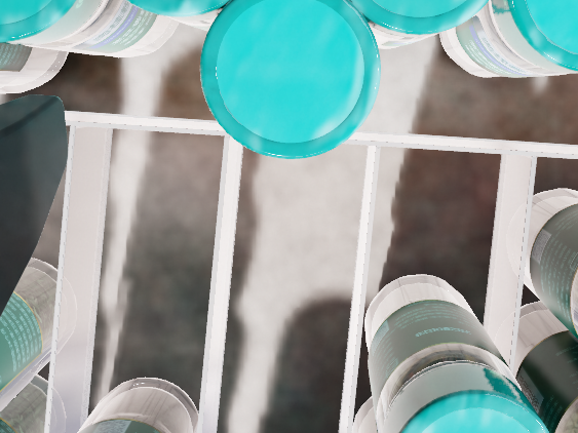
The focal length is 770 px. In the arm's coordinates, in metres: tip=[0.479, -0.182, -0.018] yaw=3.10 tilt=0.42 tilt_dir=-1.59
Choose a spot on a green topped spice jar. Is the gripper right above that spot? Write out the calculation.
Green topped spice jar: at (287, 48)
Where the gripper would land: (352, 126)
Gap right in the image ≈ -0.016 m
Gap up in the image ≈ 0.016 m
Image right, in the arm's axes = (cos(yaw), sin(yaw)) = (cos(3.10), sin(3.10)) = (-0.999, 0.042)
Image up, in the arm's axes = (-sin(yaw), cos(yaw)) = (-0.042, -0.999)
Move = gap right × image right + gap up × image up = -0.016 × (-0.999, 0.042) + 0.016 × (-0.042, -0.999) = (0.015, -0.017) m
Target = tip + move = (0.479, -0.182) + (0.015, -0.017) = (0.494, -0.199) m
Distance to move = √(0.015² + (-0.017)²) = 0.023 m
Lined up (within 0.02 m)? 0.023 ≥ 0.02, so no
